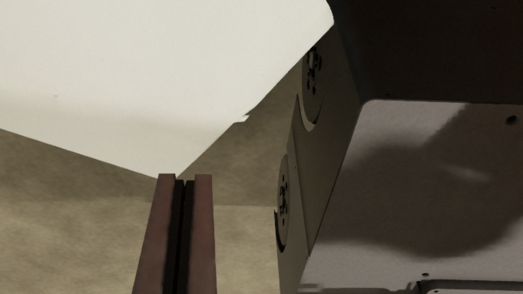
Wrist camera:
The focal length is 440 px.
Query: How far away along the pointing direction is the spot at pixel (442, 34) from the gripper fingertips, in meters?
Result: approx. 0.344 m
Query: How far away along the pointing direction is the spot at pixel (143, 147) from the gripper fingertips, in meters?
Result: approx. 0.283 m
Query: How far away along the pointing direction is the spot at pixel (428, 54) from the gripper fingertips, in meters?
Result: approx. 0.306 m
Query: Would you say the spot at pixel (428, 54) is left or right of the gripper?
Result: right
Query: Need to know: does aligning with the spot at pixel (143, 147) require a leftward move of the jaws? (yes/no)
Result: yes
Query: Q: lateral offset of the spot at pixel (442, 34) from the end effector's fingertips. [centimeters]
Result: right by 24.1 cm
